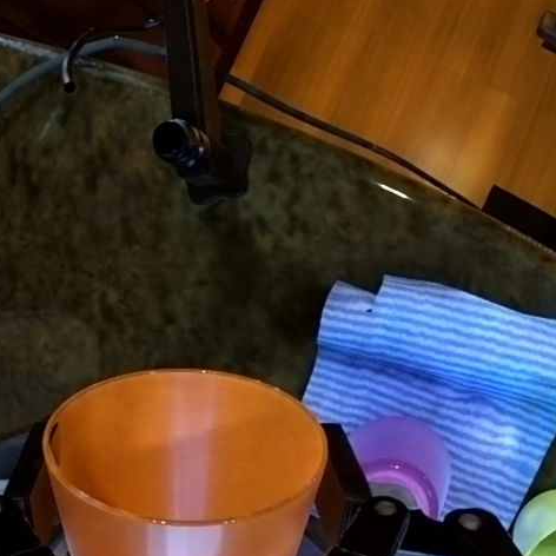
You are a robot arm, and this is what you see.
(1) Next, the distance between the orange plastic cup at (134, 456) and point (104, 51). Round it. Reply in plain English.
Solution: The distance of the orange plastic cup at (134, 456) from point (104, 51) is about 83 cm.
(2) Which one is more in the foreground, the grey cable at (17, 85) or the orange plastic cup at (134, 456)? Reply in plain English.
Solution: Of the orange plastic cup at (134, 456) and the grey cable at (17, 85), the one nearer the lens is the orange plastic cup.
(3) If I'm looking through this camera, how far away is the blue striped dish cloth at (384, 350)? Round it. Reply in plain English.
Solution: The distance from the camera to the blue striped dish cloth at (384, 350) is 34 cm.
(4) Straight-line distance, point (220, 214) to point (250, 112)? Round it. Reply in plain English.
Solution: The segment joining point (220, 214) and point (250, 112) has a length of 8 cm.
(5) How far into the scene is point (220, 214), counting from the camera? Round it. Reply in plain English.
Solution: Measured from the camera, point (220, 214) is 41 cm away.
(6) If I'm looking through this camera, how far away is point (257, 286)? Round it. Reply in plain English.
Solution: Point (257, 286) is at a depth of 40 cm.
